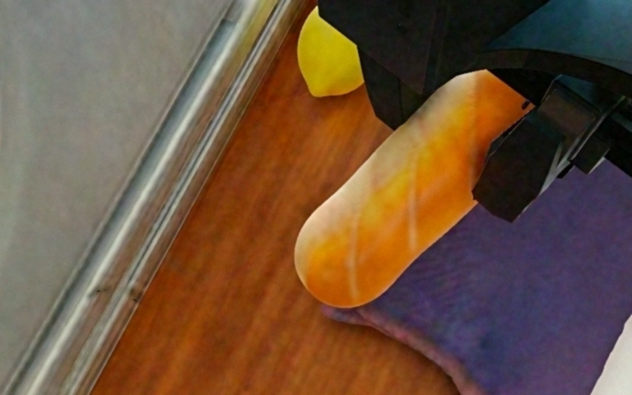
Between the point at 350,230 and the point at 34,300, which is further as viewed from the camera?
the point at 34,300

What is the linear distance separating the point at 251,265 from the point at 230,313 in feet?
0.081

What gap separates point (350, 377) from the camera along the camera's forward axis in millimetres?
221

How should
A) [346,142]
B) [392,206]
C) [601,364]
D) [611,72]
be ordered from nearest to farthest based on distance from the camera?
[611,72]
[392,206]
[601,364]
[346,142]

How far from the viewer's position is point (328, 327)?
0.231 meters

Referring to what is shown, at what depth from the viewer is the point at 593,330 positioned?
7.54 inches

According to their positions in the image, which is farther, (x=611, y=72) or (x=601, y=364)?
(x=601, y=364)

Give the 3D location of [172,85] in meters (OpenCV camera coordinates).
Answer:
(-0.066, -0.051, 0.238)

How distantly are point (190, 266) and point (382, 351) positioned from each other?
10.4 centimetres

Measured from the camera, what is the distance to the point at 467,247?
0.213m

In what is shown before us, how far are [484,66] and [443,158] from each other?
52 mm

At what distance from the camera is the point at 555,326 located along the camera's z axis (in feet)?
0.637

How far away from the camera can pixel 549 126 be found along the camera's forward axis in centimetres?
10.7

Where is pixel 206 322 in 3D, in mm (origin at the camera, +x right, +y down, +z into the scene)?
(-52, 59, 248)

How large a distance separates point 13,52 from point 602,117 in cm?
17.2

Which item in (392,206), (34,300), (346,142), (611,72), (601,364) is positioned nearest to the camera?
(611,72)

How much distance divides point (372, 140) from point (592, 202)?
10.0cm

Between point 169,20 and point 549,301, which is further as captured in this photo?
point 169,20

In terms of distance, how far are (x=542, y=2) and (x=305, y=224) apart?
8.8cm

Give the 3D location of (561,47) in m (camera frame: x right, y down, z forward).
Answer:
(0.043, -0.026, 0.091)

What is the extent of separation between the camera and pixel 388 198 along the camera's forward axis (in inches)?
5.74

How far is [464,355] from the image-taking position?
0.199 metres

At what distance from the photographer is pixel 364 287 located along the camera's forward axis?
0.480 feet
